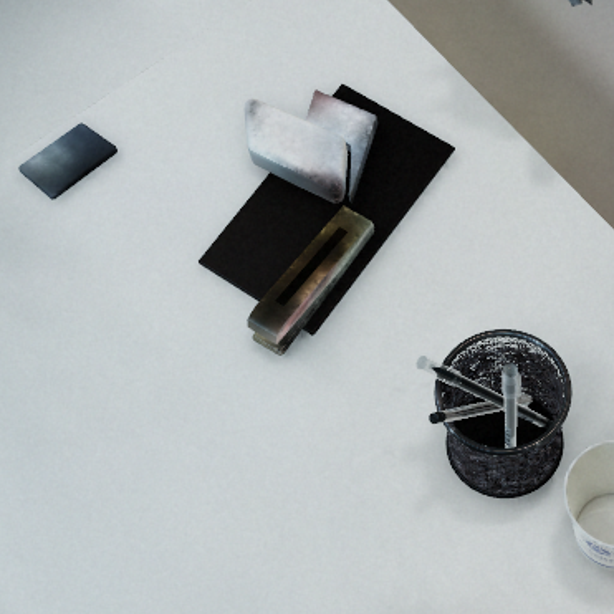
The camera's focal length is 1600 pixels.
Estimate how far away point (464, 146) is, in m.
1.252
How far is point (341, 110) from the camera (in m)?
1.251
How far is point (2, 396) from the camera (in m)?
1.178
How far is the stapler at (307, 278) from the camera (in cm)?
120.7
